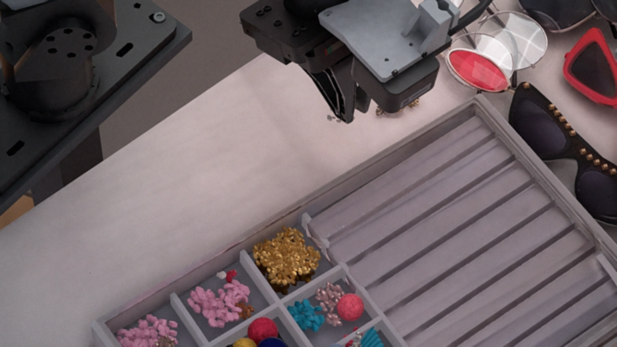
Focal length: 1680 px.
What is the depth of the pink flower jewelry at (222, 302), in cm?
116.3
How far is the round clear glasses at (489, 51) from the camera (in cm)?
124.6
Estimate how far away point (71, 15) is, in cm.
107.5
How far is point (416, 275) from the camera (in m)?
1.13
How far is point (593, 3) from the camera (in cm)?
125.5
